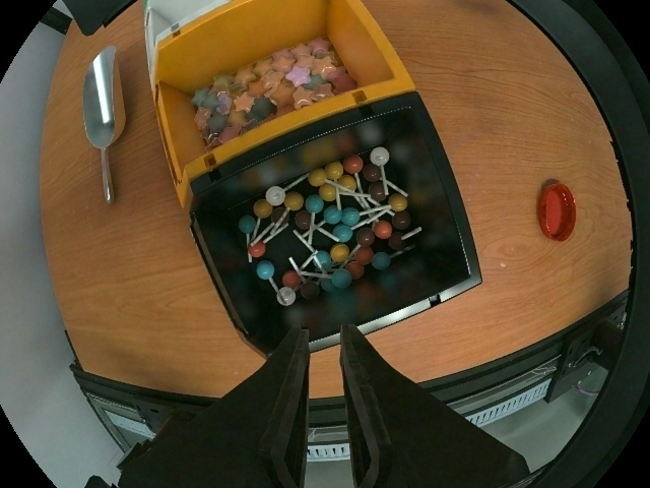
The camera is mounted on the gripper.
Identify whichever of the spot at (358, 482) and the teal lollipop at (265, 268) lies farther from the camera.
The teal lollipop at (265, 268).
Distance of the dark teal star at (259, 104) from the lens? A rough figure will do.
Around 18cm.
How far into the scene is the spot at (101, 333), counting from the camera? A rough figure will do.
Around 23cm.
I need to know if the silver metal scoop at (100, 113) is closer than 12cm to the camera.
No.
which is deeper the spot at (360, 6) or the red round lid at (556, 209)
The red round lid at (556, 209).
camera to the orange bin at (196, 63) distance pls
A rough figure will do.
Around 15cm.
From where the camera stands, is the spot at (156, 440) or the spot at (585, 230) closer?
The spot at (156, 440).
Would you say the amber lollipop at (293, 202) sits under 9.4cm away from the camera?
No.
